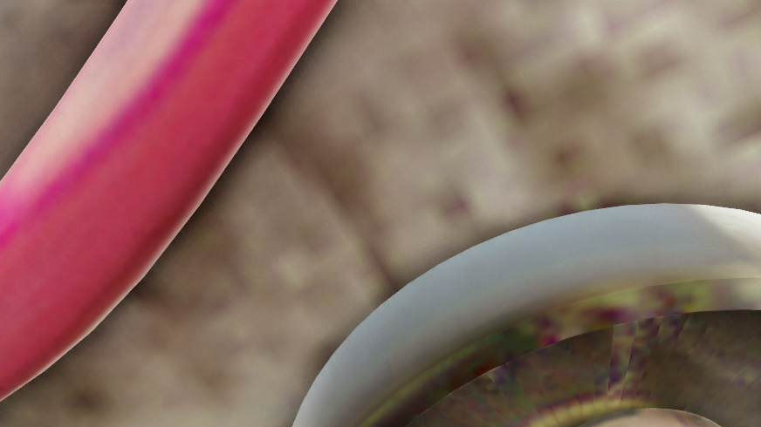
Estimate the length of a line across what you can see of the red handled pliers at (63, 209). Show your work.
True size ≈ 1.5 cm
Edges: (12, 164), (141, 278)
Size in pixels = √((141 − 12)² + (278 − 164)²) = 172 px
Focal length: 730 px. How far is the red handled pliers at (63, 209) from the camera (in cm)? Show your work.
Distance = focal length × true size ÷ size in pixels = 730 × 1.5 ÷ 172 = 6.4 cm
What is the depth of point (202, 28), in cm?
5.6
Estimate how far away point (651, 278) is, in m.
0.06
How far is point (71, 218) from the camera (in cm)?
6.3
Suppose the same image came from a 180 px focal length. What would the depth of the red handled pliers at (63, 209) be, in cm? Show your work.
Distance = focal length × true size ÷ size in pixels = 180 × 1.5 ÷ 172 = 1.6 cm
